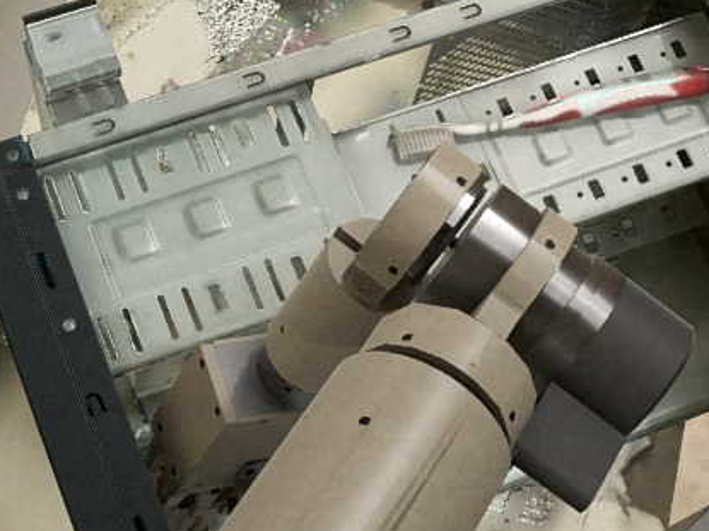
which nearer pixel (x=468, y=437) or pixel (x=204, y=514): pixel (x=468, y=437)
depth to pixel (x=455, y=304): 521 mm
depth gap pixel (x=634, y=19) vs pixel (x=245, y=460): 199 mm
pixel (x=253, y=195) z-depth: 713 mm
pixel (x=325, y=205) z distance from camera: 715 mm
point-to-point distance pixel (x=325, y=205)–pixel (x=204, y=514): 169 mm
